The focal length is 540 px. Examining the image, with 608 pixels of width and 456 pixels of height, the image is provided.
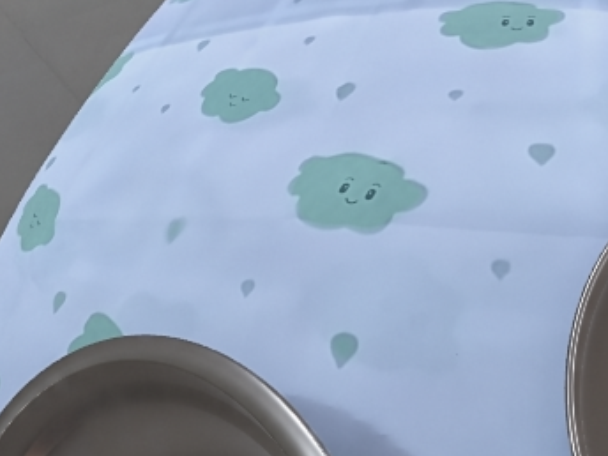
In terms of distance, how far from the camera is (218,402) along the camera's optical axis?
0.507ft

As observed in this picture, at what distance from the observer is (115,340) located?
16.8cm

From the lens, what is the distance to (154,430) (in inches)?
7.26

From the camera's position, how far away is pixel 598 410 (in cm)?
12.4

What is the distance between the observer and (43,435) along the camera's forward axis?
18.0 cm

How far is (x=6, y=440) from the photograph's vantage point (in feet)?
0.568

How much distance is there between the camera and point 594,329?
0.406 ft

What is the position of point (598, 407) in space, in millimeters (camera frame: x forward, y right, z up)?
(124, 78, -48)

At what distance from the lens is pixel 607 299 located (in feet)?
0.412

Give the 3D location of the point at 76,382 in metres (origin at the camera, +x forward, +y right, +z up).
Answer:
(0.173, -0.081, -0.052)

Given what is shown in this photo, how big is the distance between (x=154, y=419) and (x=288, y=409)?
75 mm

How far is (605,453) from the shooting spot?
119mm

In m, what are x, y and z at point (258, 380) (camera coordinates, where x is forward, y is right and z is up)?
(0.136, -0.012, -0.039)
